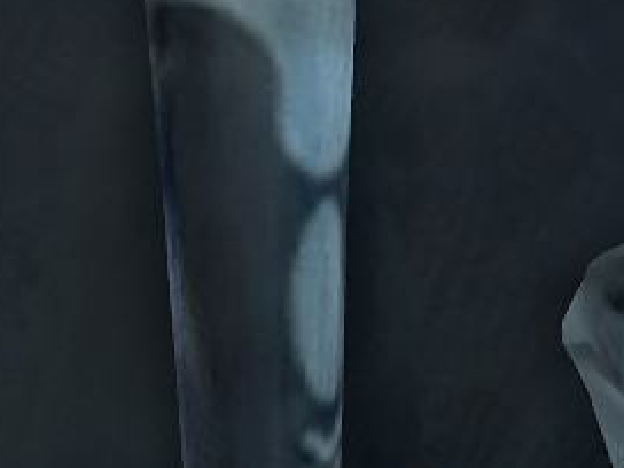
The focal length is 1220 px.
Question: Need depth of pixel (574, 356) from the camera.
Answer: 11.2 cm

Question: Please determine how far apart pixel (574, 356) and pixel (349, 33) are.
Answer: 3.7 cm

Question: So how far is pixel (271, 58) from pixel (320, 180)?
Answer: 1.1 cm

Question: What's the distance to pixel (271, 58) from the camera position?
Answer: 9.5 cm

Question: what depth is pixel (258, 464) at
Answer: 10.4 cm

